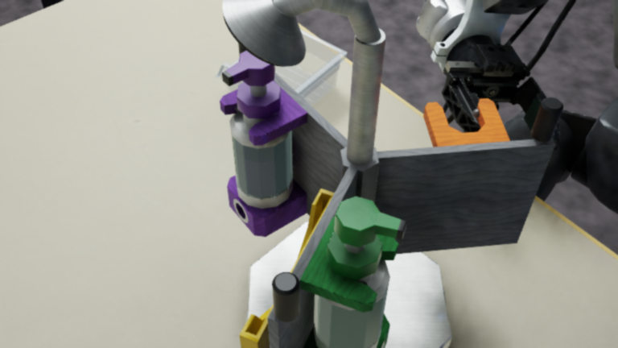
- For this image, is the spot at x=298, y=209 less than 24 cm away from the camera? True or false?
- false
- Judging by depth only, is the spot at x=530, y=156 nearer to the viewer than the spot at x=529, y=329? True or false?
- true
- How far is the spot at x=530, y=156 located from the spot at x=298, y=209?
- 16.9 cm
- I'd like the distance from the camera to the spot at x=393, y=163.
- 42.6 cm
